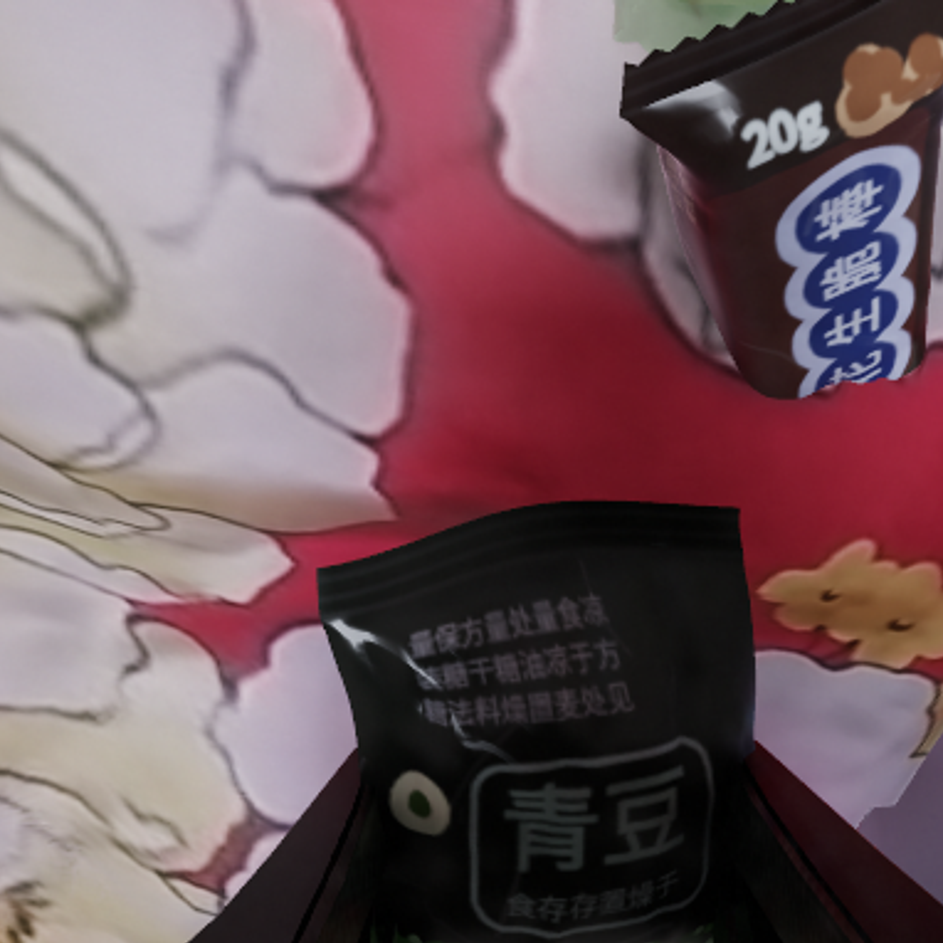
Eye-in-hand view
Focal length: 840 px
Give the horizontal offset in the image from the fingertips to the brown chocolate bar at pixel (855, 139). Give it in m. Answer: Right: 0.033 metres
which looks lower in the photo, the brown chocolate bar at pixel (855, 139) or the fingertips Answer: The fingertips
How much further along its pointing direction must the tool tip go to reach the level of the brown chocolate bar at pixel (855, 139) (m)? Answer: Approximately 0.025 metres
